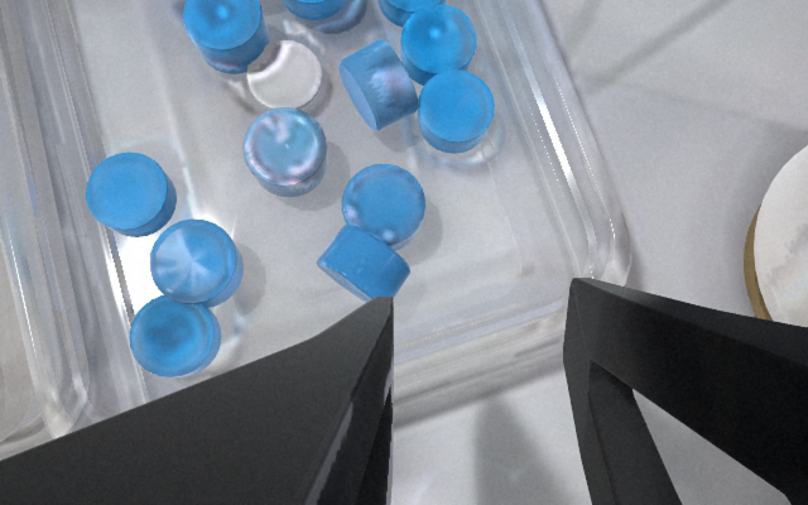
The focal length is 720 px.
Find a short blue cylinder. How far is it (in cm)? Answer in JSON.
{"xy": [171, 349], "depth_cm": 16.1}
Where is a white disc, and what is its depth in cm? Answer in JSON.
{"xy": [275, 67], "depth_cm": 18.0}
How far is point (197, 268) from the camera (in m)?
0.162
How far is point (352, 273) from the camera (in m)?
0.157
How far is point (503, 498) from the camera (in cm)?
16.8
